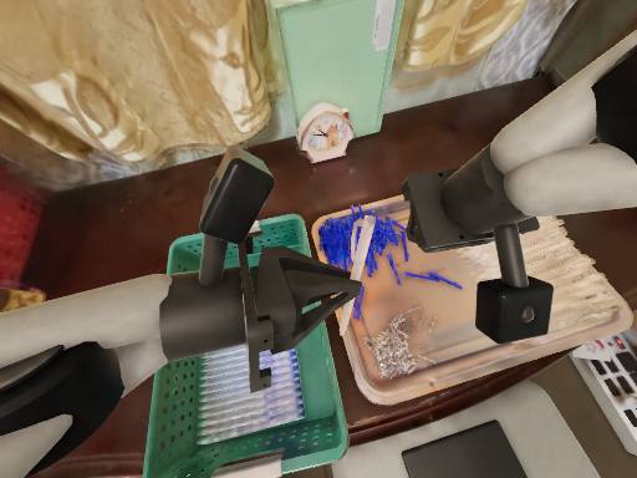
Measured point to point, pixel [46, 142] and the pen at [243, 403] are 55.5 centimeters apart.
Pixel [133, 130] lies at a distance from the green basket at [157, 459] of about 52.5 centimeters.
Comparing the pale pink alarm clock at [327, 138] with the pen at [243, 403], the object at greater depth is the pale pink alarm clock.
